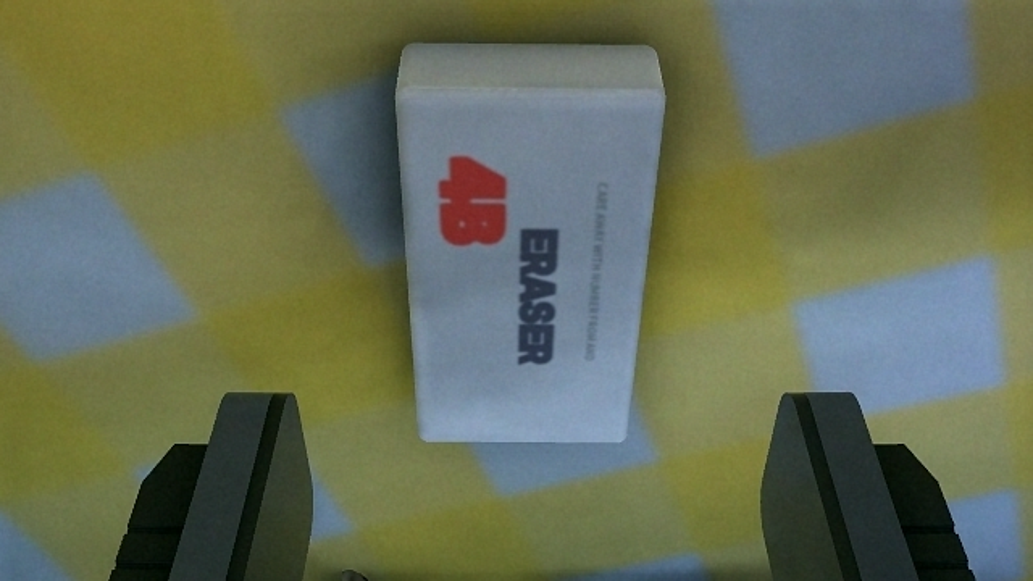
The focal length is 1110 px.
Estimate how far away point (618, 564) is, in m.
0.203
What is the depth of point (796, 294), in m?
0.160
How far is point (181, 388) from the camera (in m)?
0.173
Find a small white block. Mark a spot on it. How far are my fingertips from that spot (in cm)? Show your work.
Where the fingertips would meet: at (538, 469), depth ≈ 12.1 cm
Small white block: at (577, 186), depth ≈ 13.2 cm
Forward = object depth - fingertip depth = 13.2 - 12.1 = 1.1 cm
Right of the fingertips ≈ 0.5 cm
Down from the fingertips ≈ -3.2 cm
Total distance = sqrt(forward^2 + right^2 + down^2) = sqrt(1.1^2 + 0.5^2 + (-3.2)^2) = 3.4 cm
